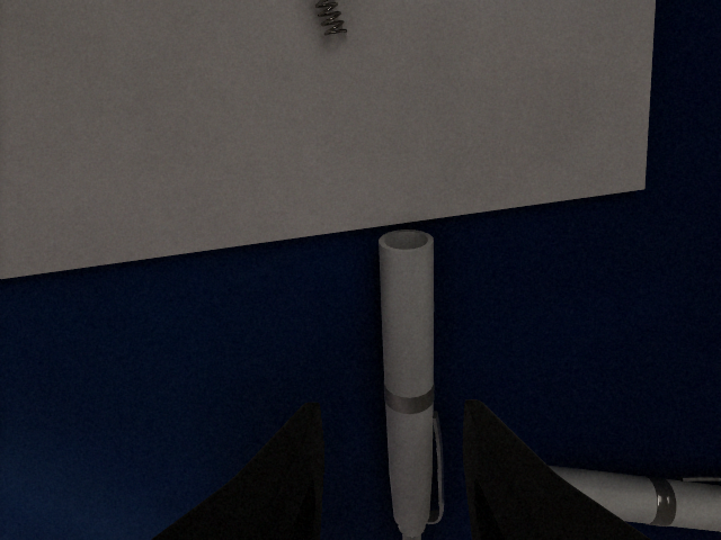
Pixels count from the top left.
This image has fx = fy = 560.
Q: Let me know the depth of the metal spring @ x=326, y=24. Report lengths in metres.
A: about 0.100 m
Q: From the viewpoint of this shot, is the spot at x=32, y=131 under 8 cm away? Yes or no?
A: no
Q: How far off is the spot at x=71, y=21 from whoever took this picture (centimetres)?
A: about 10.3 cm
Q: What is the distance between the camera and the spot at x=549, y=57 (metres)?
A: about 0.102 m
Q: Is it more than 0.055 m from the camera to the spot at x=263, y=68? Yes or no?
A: yes
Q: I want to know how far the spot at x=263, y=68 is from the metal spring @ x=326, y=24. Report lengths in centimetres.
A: about 1.4 cm
